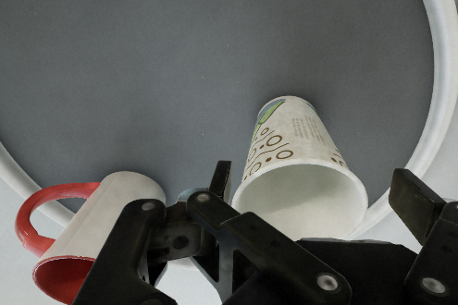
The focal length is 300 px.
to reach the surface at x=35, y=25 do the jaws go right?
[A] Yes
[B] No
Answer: B
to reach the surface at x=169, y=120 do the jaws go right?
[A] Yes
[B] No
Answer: B
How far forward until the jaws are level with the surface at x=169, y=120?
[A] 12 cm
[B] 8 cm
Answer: A
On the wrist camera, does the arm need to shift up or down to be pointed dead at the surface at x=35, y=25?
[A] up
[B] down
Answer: A
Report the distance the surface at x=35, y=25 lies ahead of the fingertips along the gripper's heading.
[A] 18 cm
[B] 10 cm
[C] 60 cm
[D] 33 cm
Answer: B
